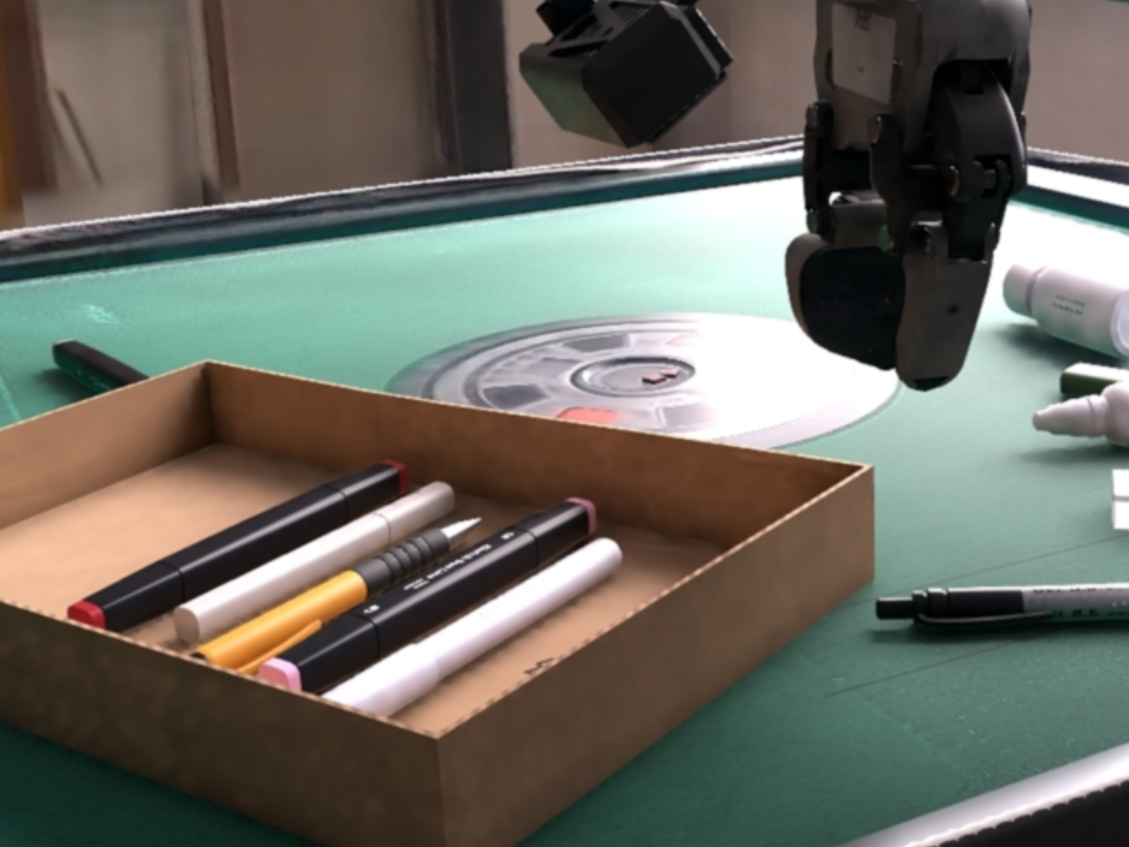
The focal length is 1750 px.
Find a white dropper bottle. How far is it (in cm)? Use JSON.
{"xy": [1126, 427], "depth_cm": 70.2}
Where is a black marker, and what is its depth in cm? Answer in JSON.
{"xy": [395, 607], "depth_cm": 54.5}
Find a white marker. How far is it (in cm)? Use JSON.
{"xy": [456, 644], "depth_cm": 52.6}
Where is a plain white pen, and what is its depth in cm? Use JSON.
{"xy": [367, 536], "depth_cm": 62.0}
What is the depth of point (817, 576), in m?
0.56
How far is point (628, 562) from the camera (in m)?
0.61
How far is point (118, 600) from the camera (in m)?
0.56
